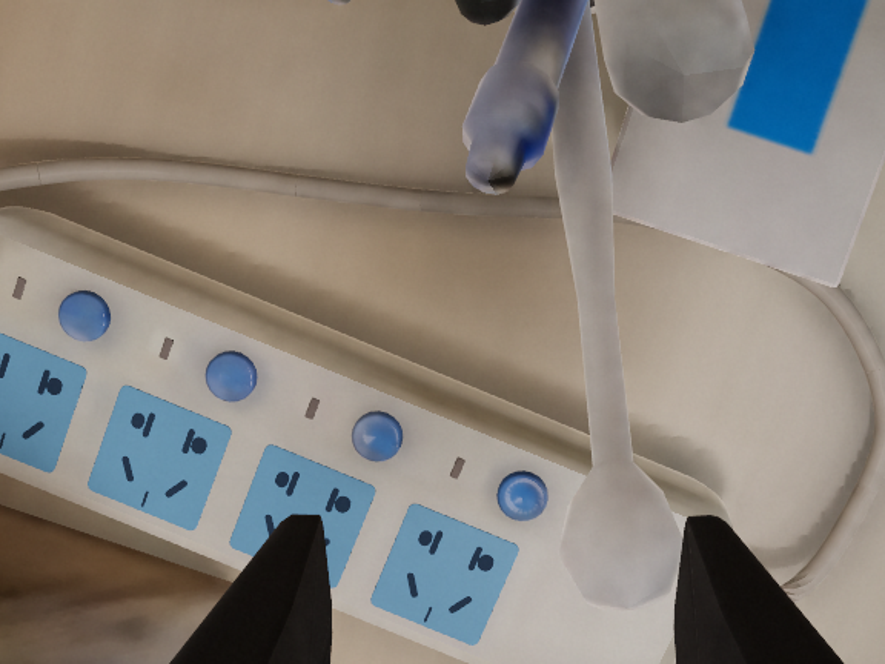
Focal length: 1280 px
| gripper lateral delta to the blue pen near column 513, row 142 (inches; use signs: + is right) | 0.1 |
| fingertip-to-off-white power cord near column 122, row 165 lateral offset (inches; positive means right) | -4.1 |
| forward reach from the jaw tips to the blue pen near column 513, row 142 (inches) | 3.6 |
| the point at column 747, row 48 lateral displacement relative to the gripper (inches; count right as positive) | 1.1 |
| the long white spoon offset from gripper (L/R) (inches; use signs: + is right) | 0.6 |
